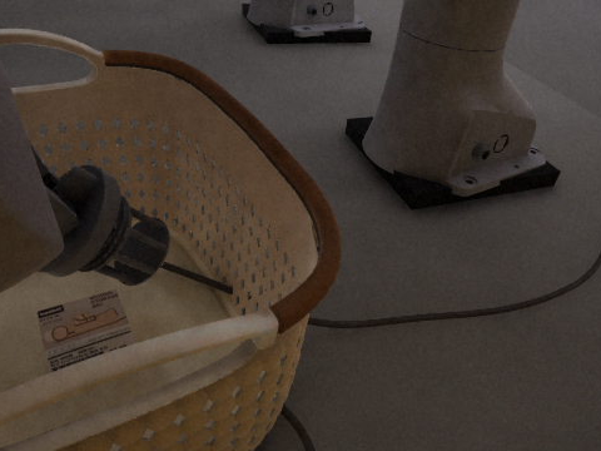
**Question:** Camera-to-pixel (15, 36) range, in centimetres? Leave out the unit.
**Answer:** 34.1

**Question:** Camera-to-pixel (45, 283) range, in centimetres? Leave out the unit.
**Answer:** 38.3

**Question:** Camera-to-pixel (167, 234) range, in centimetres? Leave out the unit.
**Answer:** 32.3

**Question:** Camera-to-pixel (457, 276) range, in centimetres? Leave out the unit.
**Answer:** 43.7

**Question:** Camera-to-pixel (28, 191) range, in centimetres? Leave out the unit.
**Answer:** 19.0

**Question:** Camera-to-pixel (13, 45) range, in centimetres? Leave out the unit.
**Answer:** 75.7

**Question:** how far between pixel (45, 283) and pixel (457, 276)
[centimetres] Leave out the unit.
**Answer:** 33.6

